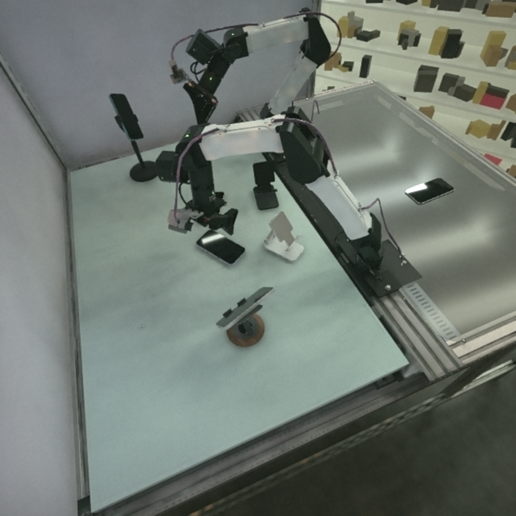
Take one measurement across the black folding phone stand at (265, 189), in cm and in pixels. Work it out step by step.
Actual span ≈ 14.7 cm
Edges: (261, 162), (268, 209)
Span in pixels = √((268 − 261)² + (209 − 162)²) = 48 px
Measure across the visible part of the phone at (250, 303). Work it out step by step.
Actual span ≈ 15.0 cm
Edges: (219, 328), (271, 287)
Span in pixels = √((271 − 219)² + (328 − 287)²) = 66 px
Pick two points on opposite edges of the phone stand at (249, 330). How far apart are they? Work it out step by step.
Actual span ≈ 9.1 cm
Edges: (233, 343), (262, 320)
Span in pixels = √((262 − 233)² + (343 − 320)²) = 37 px
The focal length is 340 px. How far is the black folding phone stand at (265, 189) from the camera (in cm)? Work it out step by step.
Distance from the camera = focal length × actual span ÷ span in pixels = 340 × 14.7 ÷ 48 = 104.1 cm
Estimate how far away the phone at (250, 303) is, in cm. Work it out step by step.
Distance from the camera = focal length × actual span ÷ span in pixels = 340 × 15.0 ÷ 66 = 77.3 cm
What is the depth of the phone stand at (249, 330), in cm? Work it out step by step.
Distance from the camera = focal length × actual span ÷ span in pixels = 340 × 9.1 ÷ 37 = 83.6 cm
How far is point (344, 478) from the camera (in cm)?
127.6
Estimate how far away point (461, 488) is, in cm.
123.3
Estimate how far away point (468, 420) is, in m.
1.369
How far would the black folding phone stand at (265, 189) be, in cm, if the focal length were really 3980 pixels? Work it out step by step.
Distance from the camera = focal length × actual span ÷ span in pixels = 3980 × 14.7 ÷ 48 = 1218.9 cm
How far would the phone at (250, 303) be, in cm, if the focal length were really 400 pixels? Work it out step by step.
Distance from the camera = focal length × actual span ÷ span in pixels = 400 × 15.0 ÷ 66 = 90.9 cm
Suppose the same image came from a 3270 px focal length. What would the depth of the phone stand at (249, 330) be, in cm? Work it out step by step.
Distance from the camera = focal length × actual span ÷ span in pixels = 3270 × 9.1 ÷ 37 = 804.2 cm
